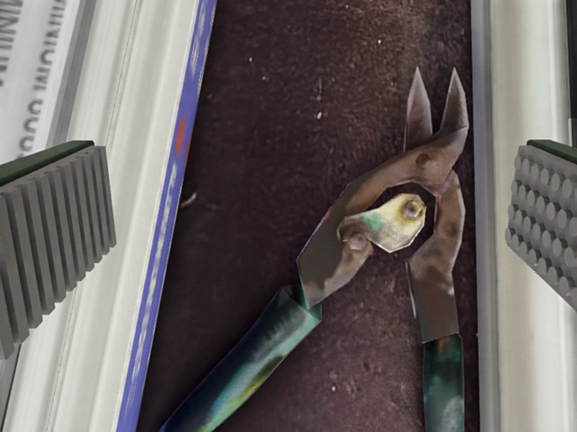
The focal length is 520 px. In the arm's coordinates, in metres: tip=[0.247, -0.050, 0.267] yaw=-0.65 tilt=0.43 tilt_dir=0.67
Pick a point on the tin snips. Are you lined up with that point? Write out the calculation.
Tin snips: at (237, 382)
Going straight down, the gripper lands at: (269, 232)
Offset right in the picture: about -0.015 m
Offset up in the picture: about -0.076 m
Picture right, in the arm's axes = (cos(yaw), sin(yaw)) = (cos(-0.65), sin(-0.65)) = (0.796, -0.605)
Picture up, in the arm's axes = (-sin(yaw), cos(yaw)) = (0.605, 0.796)
Move = offset right * picture right + offset up * picture up = -0.015 * (0.796, -0.605) + (-0.076) * (0.605, 0.796) = (-0.058, -0.051) m
New position = tip + move = (0.247, -0.050) + (-0.058, -0.051) = (0.189, -0.101) m
Length of the move = sqrt((-0.058)^2 + (-0.051)^2) = 0.077 m
Lined up (within 0.02 m)? 0.077 >= 0.02, so no
